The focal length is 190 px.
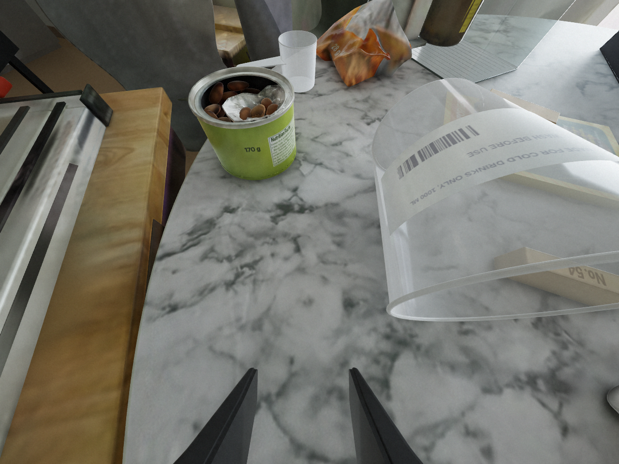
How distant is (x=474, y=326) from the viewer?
0.438ft

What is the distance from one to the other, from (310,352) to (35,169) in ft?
1.053

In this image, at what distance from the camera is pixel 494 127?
0.082m

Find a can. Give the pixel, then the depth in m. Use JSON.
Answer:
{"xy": [266, 156], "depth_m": 0.167}

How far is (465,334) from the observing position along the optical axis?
0.131 metres

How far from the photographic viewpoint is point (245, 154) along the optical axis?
6.34 inches

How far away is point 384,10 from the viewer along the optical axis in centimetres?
24.7

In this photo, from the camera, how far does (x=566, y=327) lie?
135 millimetres

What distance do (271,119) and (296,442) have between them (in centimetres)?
20.8

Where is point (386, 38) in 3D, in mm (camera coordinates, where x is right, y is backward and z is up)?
(105, -254, 264)

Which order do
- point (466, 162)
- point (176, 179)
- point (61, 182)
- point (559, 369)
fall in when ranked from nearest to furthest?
point (466, 162)
point (559, 369)
point (61, 182)
point (176, 179)

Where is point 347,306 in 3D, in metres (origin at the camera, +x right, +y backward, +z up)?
(0.028, -0.138, -0.055)

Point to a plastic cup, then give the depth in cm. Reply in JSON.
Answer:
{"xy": [449, 201], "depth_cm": 7.6}

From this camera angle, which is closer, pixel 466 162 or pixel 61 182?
pixel 466 162

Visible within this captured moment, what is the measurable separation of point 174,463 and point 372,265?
0.141 metres

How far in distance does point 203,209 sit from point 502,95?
359mm

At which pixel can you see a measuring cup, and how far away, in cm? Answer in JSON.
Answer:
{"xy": [304, 52], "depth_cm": 22.1}

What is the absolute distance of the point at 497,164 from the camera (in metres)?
0.071

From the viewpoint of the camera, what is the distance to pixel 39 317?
0.153 metres
